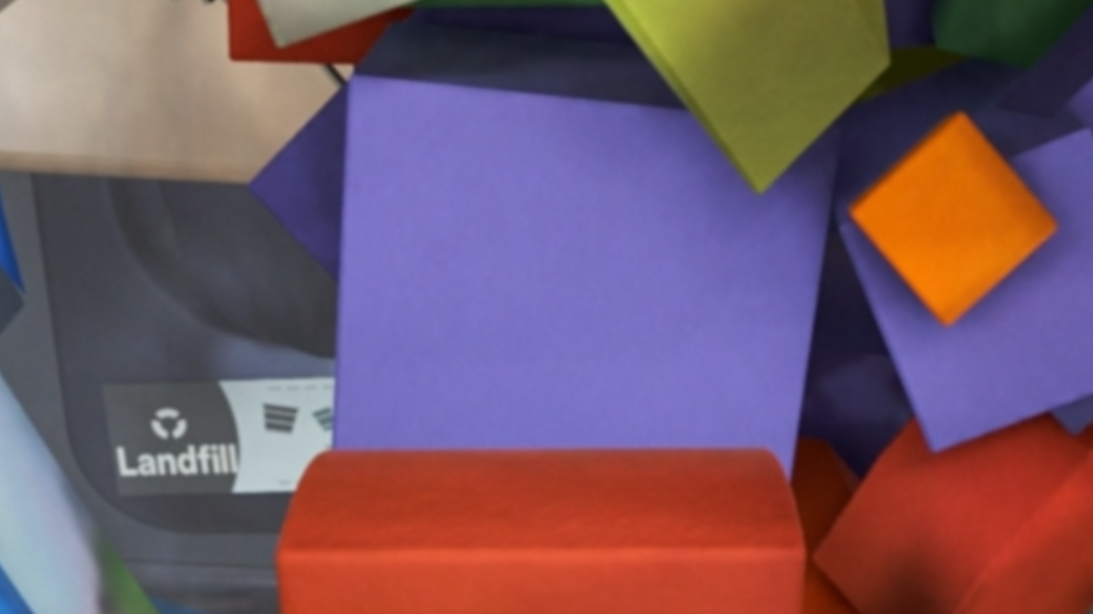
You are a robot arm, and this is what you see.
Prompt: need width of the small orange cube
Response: 20 mm

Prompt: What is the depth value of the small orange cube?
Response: 231 mm

